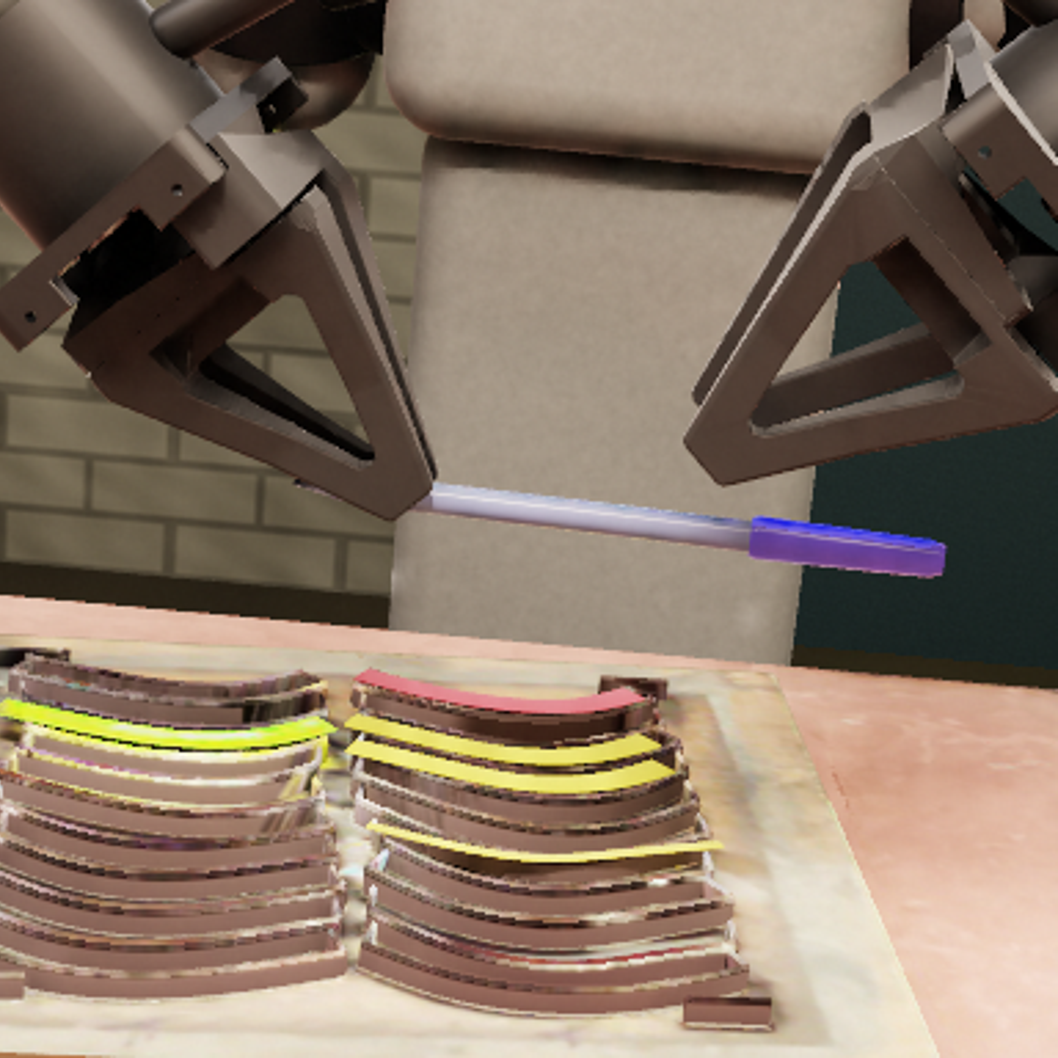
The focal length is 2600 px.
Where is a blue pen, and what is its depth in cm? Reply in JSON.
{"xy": [467, 500], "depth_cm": 61.8}
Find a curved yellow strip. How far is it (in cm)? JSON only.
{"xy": [362, 748], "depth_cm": 68.4}
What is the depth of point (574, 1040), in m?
0.567
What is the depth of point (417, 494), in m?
0.616
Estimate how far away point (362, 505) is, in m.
0.618
